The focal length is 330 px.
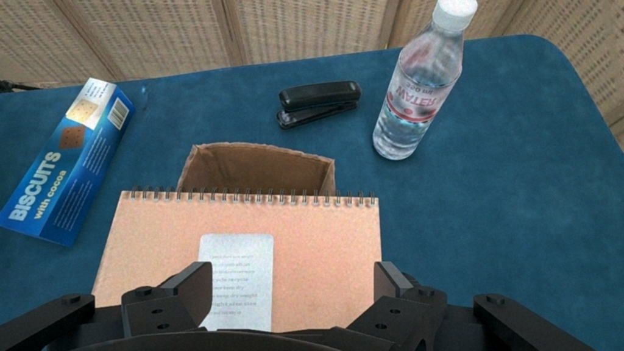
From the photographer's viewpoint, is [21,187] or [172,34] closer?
[21,187]

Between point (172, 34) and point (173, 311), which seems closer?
point (173, 311)

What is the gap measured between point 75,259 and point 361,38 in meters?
1.035

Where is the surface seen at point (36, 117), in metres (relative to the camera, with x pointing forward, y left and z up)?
(0.485, 0.403, 0.084)

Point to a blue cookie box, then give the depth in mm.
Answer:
(97, 111), 428 mm

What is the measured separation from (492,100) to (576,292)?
281mm

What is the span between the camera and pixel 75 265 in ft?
1.306

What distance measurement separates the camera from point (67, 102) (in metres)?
0.497

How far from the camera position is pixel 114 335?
9.6cm

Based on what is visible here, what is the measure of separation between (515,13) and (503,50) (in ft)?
2.659

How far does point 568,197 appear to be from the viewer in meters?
0.445

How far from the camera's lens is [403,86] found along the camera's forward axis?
33.3cm

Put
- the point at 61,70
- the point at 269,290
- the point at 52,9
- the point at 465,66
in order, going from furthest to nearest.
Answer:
the point at 61,70 > the point at 52,9 > the point at 465,66 > the point at 269,290

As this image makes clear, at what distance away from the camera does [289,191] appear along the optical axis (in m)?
0.370

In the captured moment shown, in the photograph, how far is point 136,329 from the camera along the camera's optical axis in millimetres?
69

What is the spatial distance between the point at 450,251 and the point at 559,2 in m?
1.053

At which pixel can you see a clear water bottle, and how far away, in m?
[434,48], 0.291 m

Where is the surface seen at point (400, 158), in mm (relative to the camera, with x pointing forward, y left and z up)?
(449, -119, 23)

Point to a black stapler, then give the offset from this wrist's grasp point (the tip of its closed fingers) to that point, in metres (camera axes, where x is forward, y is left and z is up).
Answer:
(328,95), offset (0.298, -0.031, 0.156)

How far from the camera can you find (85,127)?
0.418 metres
